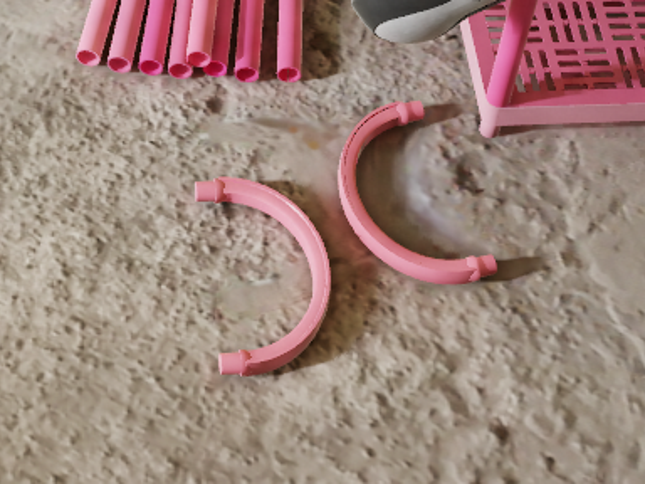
Need depth of the pink tube at (291, 34) from the camera. Report lengths in m. Just the number. 2.09
What is the depth value of the pink curved handle at (445, 276)? Report lengths in m. Just the number. 1.94
Range to the spot at (378, 242)? Report lengths in m. Just the number. 1.95
Depth to the spot at (249, 194), please. Report lengths in m. Just the number. 1.97
